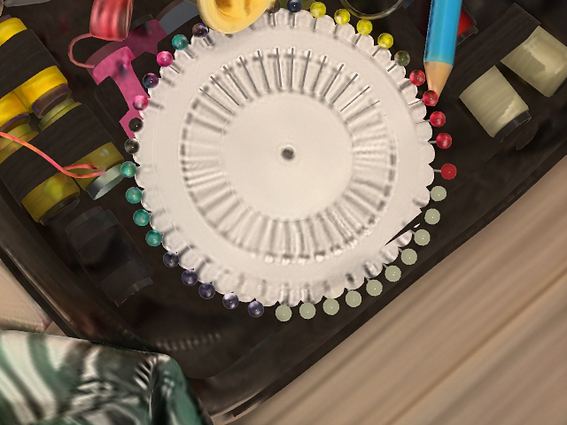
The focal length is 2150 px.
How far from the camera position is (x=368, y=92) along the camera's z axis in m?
0.559

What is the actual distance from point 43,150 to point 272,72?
0.063 meters

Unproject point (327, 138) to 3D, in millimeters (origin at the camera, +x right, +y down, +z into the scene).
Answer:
(11, -19, 554)

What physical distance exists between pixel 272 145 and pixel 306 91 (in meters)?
0.017

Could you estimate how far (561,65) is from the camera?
57.5 cm

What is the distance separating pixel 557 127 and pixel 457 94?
0.093 ft

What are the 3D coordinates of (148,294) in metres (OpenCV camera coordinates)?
(-0.035, 0.021, 0.562)

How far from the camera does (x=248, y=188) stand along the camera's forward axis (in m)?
0.547

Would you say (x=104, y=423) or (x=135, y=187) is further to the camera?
(x=135, y=187)

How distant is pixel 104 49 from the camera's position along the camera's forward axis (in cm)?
56.3

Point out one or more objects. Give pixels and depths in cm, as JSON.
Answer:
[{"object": "olive spool", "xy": [47, 195], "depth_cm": 55.3}, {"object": "blue pencil", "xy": [449, 28], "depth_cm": 56.7}, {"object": "white pin wheel", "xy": [240, 144], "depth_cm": 54.9}, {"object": "thin ring", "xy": [361, 16], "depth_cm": 57.0}, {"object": "small cream thread spool", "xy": [491, 111], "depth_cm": 57.3}]

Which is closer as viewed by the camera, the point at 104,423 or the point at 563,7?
the point at 104,423

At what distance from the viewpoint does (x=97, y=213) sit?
0.560 meters

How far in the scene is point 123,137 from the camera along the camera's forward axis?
0.570m

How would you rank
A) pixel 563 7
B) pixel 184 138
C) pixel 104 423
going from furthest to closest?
pixel 563 7, pixel 184 138, pixel 104 423

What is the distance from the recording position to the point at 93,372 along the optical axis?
514 mm

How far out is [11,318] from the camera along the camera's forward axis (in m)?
0.558

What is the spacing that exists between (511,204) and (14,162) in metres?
0.133
